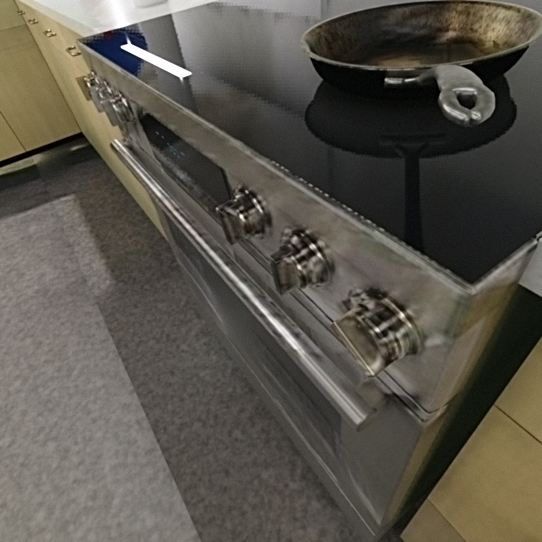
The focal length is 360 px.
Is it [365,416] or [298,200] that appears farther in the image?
[365,416]

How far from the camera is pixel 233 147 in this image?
306 mm

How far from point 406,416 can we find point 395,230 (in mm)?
184

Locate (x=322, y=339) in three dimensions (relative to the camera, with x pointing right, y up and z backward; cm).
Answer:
(5.4, -7.2, -38.1)

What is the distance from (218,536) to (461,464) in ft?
2.241

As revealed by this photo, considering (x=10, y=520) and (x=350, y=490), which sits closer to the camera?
(x=350, y=490)

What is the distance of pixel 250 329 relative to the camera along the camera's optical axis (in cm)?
66.3

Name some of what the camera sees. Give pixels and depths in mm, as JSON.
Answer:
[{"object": "pan", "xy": [372, 59], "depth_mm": 386}, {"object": "range knob", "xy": [376, 341], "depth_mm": 225}]

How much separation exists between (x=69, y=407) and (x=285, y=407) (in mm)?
750

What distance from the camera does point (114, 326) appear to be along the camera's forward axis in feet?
4.339

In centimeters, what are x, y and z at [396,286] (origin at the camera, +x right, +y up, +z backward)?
(7.3, -0.9, -21.3)

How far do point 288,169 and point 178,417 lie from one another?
97.8cm

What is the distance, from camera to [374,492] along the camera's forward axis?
1.655 feet

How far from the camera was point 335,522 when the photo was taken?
831mm

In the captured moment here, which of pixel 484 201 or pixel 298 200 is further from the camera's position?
pixel 298 200

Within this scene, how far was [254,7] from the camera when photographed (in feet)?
2.181

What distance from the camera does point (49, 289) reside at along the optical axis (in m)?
1.508

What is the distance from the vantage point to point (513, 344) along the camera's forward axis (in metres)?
0.338
